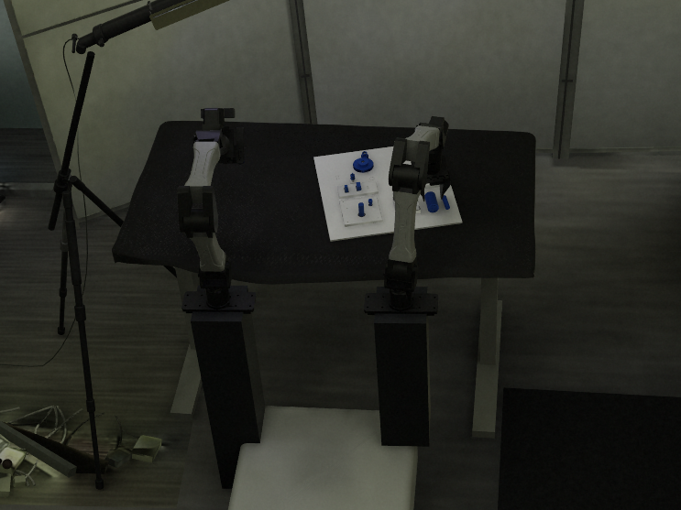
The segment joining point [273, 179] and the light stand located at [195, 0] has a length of 0.74 metres.
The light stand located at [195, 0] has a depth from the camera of 3.63 metres.
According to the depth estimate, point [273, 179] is 4.20 metres from the camera.
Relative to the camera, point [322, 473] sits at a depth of 4.03 metres.
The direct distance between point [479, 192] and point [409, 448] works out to 0.78 metres.
